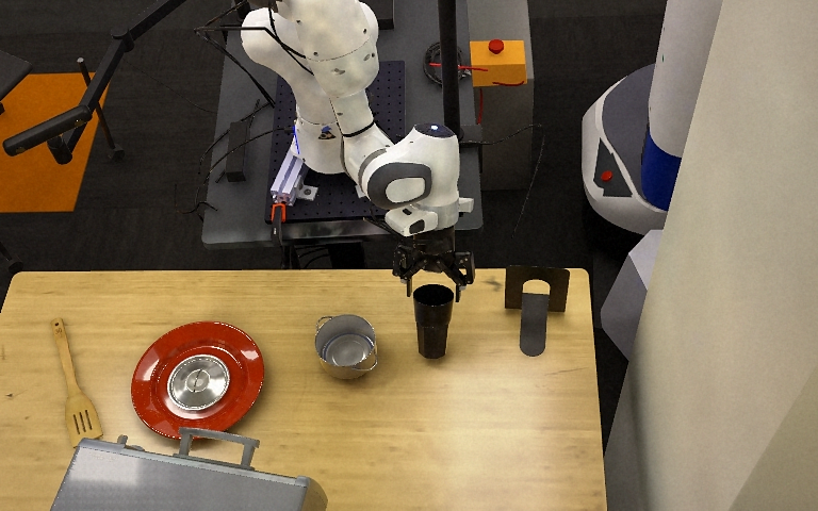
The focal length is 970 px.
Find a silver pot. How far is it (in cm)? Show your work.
Pixel: (350, 360)
Edge pixels: (346, 314), (346, 378)
Apparent size = 378 − 314 = 64 px
Physical size ≈ 12.6 cm
Depth = focal length × physical size / apparent size = 970 × 12.6 / 64 = 191.0 cm
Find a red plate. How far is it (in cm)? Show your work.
Pixel: (243, 351)
Edge pixels: (131, 392), (264, 365)
Apparent size = √((264 − 131)² + (392 − 365)²) = 136 px
Physical size ≈ 25.7 cm
Depth = focal length × physical size / apparent size = 970 × 25.7 / 136 = 183.3 cm
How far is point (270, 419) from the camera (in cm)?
182.1
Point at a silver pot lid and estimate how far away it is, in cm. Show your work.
Pixel: (202, 386)
Edge pixels: (175, 404), (221, 359)
Apparent size = √((221 − 175)² + (404 − 359)²) = 64 px
Physical size ≈ 12.1 cm
Depth = focal length × physical size / apparent size = 970 × 12.1 / 64 = 183.4 cm
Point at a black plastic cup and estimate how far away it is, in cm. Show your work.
Pixel: (428, 327)
Edge pixels: (433, 284), (433, 358)
Apparent size = 358 − 284 = 74 px
Physical size ≈ 14.2 cm
Depth = focal length × physical size / apparent size = 970 × 14.2 / 74 = 186.1 cm
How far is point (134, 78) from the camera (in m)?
3.38
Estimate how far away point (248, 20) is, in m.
1.78
